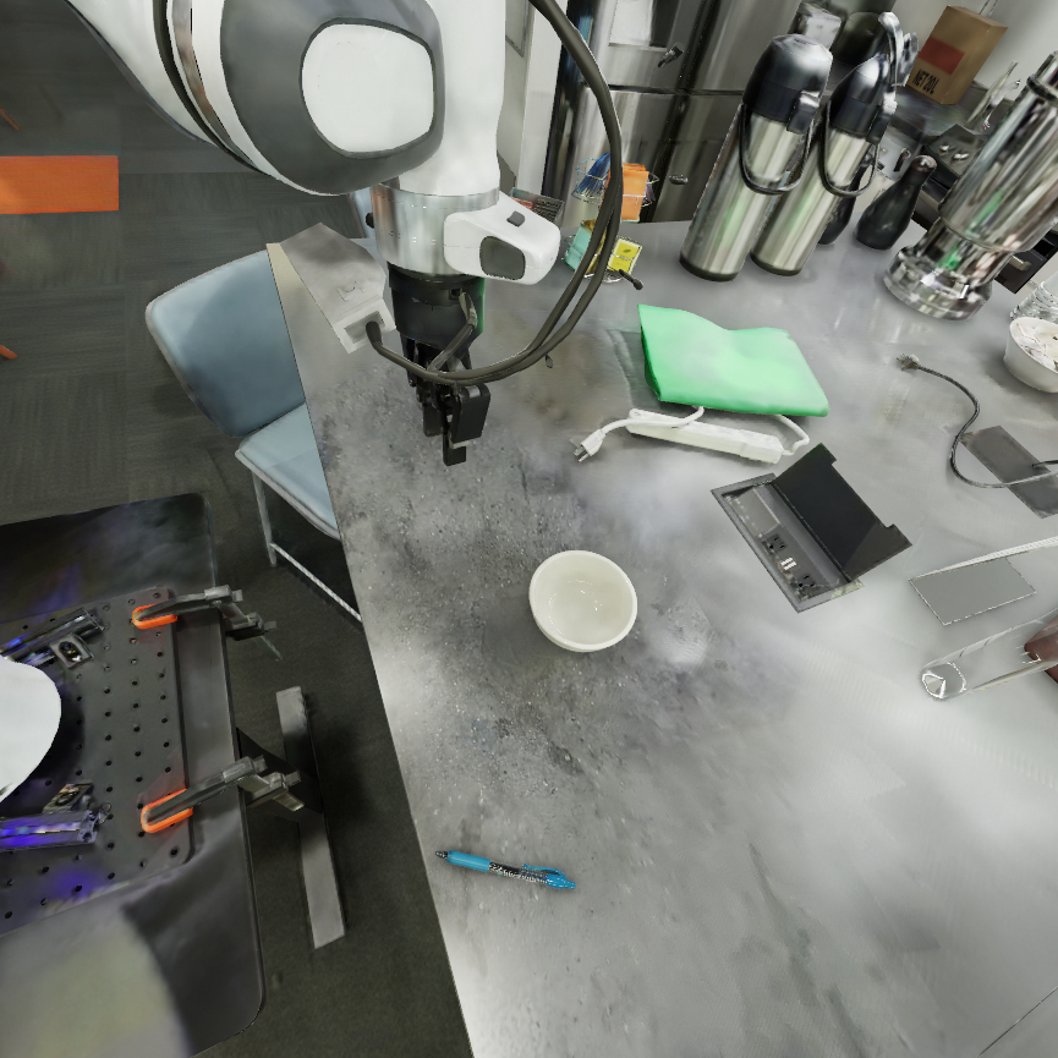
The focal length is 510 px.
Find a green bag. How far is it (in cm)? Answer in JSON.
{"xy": [711, 354], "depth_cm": 94.8}
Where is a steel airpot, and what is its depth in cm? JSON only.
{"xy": [721, 247], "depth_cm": 109.1}
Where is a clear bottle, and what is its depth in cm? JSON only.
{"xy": [1006, 665], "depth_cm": 57.6}
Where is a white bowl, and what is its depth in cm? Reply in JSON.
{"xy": [581, 612], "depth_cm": 66.0}
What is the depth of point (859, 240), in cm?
136.3
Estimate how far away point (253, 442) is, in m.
1.19
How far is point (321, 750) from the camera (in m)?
1.42
